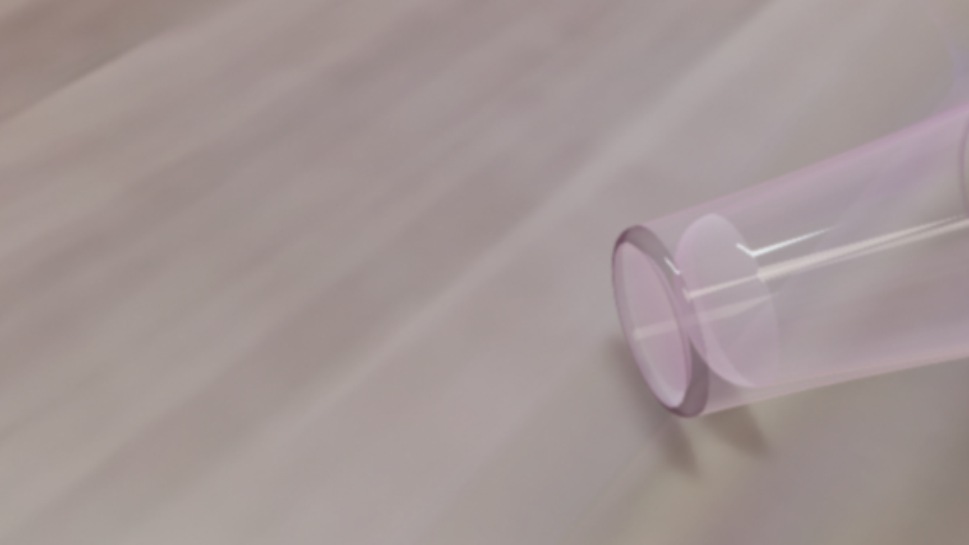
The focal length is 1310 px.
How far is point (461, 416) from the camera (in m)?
0.164
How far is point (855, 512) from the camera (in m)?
0.151
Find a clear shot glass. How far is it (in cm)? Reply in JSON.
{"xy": [715, 293], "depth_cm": 14.8}
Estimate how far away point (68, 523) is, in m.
0.152
